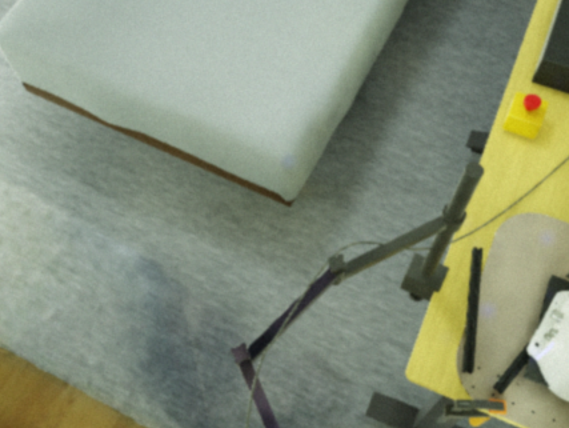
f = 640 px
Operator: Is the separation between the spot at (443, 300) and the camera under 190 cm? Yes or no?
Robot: Yes.
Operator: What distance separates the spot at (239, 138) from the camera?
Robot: Approximately 187 cm.
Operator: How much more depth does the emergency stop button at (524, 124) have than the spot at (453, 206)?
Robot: Approximately 41 cm.
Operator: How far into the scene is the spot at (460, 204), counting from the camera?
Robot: Approximately 106 cm.
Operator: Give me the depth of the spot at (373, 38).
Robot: Approximately 215 cm.
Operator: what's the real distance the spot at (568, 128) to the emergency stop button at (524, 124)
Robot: Approximately 13 cm.
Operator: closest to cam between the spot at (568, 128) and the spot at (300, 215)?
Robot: The spot at (568, 128).
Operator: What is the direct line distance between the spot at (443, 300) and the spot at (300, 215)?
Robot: Approximately 104 cm.
